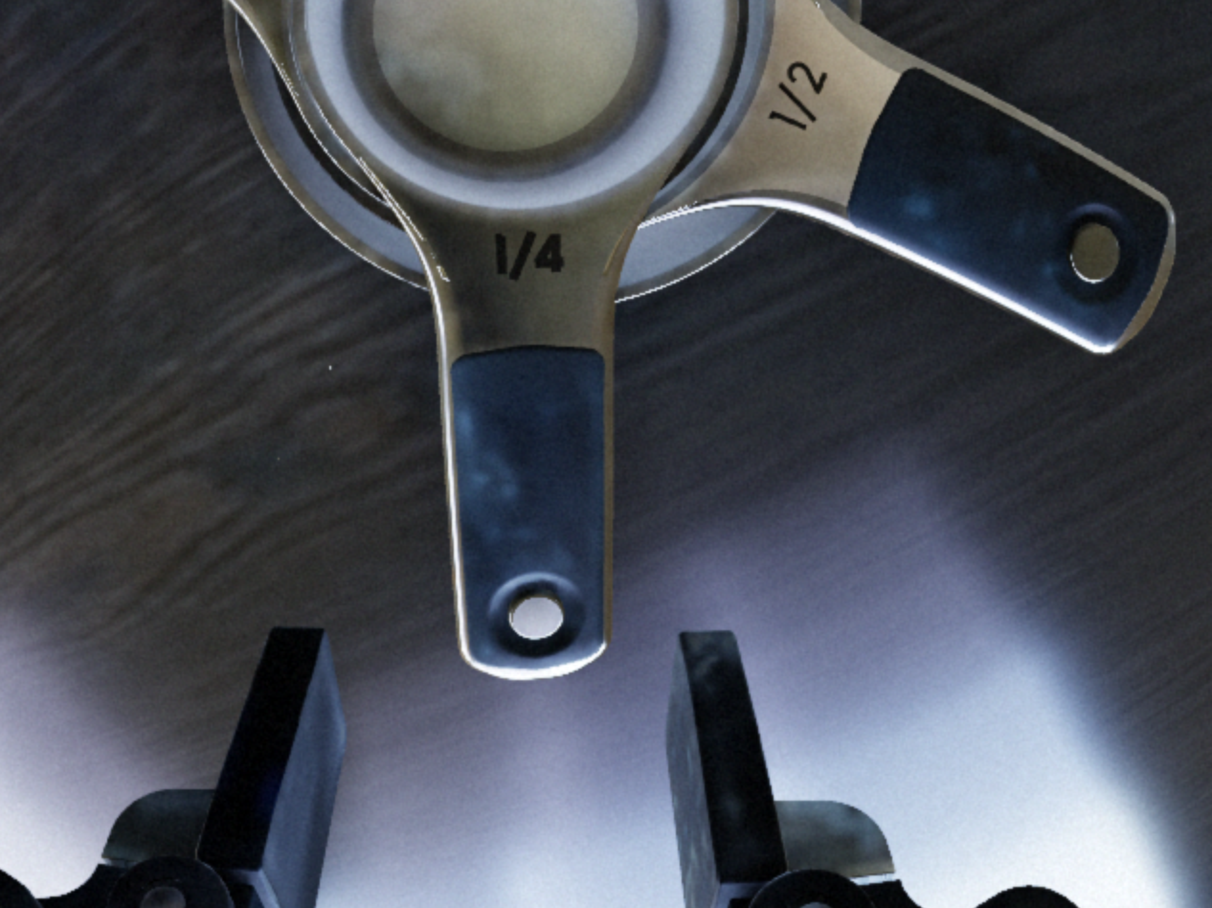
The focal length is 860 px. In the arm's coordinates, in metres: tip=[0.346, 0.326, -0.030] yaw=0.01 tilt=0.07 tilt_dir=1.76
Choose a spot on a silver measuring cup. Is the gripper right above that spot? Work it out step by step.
Silver measuring cup: at (527, 167)
Where the gripper would land: (510, 591)
Error right in the image ≈ 0.003 m
Error up in the image ≈ 0.060 m
Image right, in the arm's axes = (cos(yaw), sin(yaw)) = (cos(0.01), sin(0.01)) = (1.000, 0.010)
Image up, in the arm's axes = (-sin(yaw), cos(yaw)) = (-0.010, 1.000)
Move = error right × image right + error up × image up = 0.003 × (1.000, 0.010) + 0.060 × (-0.010, 1.000) = (0.002, 0.060) m
New position = tip + move = (0.346, 0.326) + (0.002, 0.060) = (0.348, 0.386) m
Length of the move = √(0.002² + 0.060²) = 0.060 m
Lined up (within 0.02 m)? 0.060 ≥ 0.02, so no
